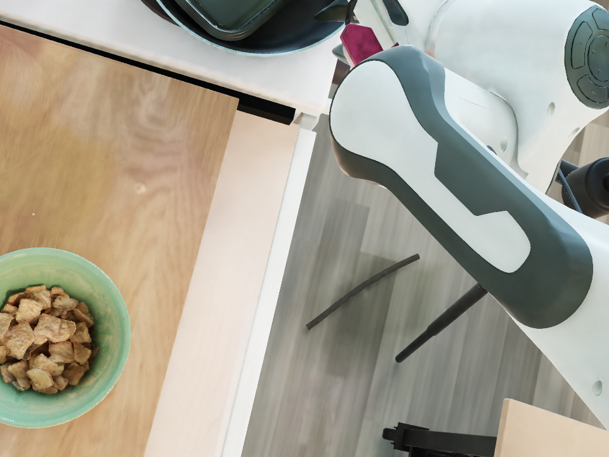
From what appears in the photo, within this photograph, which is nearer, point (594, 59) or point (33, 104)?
point (594, 59)

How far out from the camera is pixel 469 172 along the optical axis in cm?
59.3

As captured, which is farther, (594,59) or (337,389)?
(337,389)

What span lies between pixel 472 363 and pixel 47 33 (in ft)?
4.04

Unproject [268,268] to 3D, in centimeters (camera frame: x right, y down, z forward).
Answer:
(-3.7, 4.1, 99.6)

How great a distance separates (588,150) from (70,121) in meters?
1.41

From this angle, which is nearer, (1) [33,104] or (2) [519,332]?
(1) [33,104]

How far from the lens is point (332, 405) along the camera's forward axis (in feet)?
6.16

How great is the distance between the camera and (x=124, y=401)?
2.986 ft

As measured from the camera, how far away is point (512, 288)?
55.6cm

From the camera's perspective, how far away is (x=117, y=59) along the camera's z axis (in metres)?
0.97

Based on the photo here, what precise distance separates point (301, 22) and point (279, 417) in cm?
103.4

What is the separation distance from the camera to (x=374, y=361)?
1.91 m

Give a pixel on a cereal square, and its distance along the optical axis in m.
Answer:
(20, 343), 0.870 m

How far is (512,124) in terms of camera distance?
69.7 cm

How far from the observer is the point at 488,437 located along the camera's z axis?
1392 millimetres

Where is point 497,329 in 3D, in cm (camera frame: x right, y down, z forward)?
(38.8, 20.4, 197.0)

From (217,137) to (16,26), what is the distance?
8.96 inches
